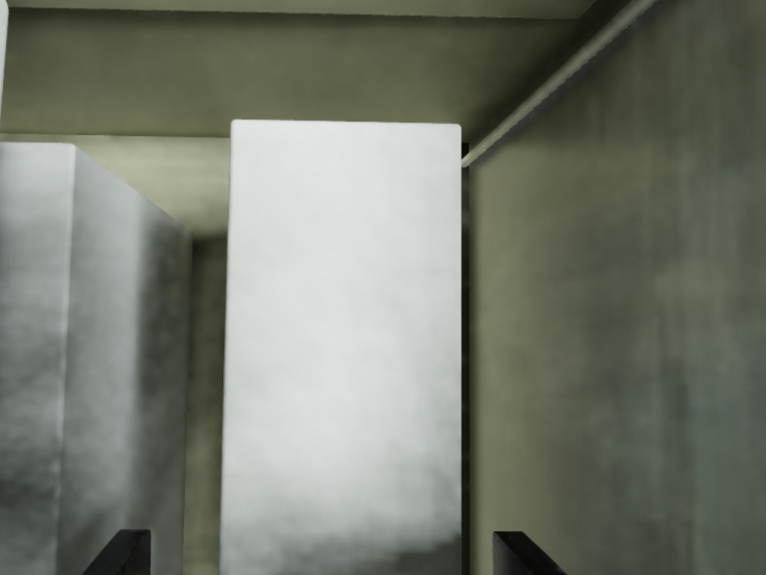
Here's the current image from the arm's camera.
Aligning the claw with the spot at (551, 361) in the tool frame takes 9.0 cm right and 4.6 cm up.
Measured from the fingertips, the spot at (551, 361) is 11.7 cm away.
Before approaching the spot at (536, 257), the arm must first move 9.0 cm right and 8.7 cm up.
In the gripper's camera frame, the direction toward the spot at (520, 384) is up.
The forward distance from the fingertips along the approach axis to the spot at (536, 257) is 7.1 cm.
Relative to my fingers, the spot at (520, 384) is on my right.
